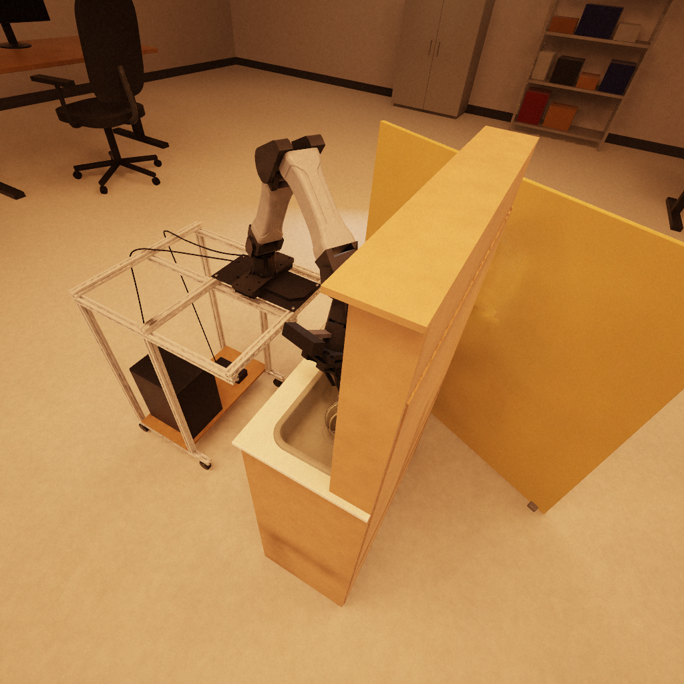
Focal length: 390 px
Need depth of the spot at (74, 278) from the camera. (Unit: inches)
approximately 82.3 inches

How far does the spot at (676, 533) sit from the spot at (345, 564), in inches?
approximately 49.5 inches

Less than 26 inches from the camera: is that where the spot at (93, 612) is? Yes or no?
no

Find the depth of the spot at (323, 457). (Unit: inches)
approximately 30.5 inches

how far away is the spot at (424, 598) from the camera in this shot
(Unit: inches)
approximately 45.1 inches

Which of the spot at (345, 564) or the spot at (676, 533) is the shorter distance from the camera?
the spot at (345, 564)

